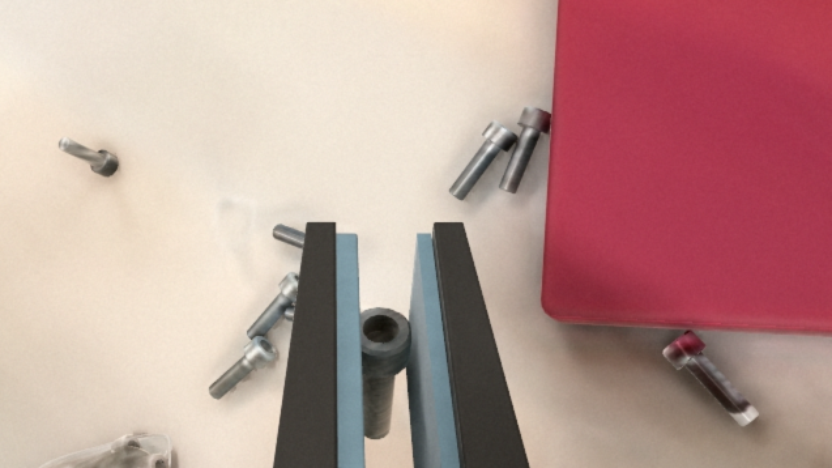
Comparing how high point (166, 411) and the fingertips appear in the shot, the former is lower.
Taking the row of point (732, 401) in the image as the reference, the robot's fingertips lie above it.
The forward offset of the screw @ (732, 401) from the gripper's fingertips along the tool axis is 0.039m.
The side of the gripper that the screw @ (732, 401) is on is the right.
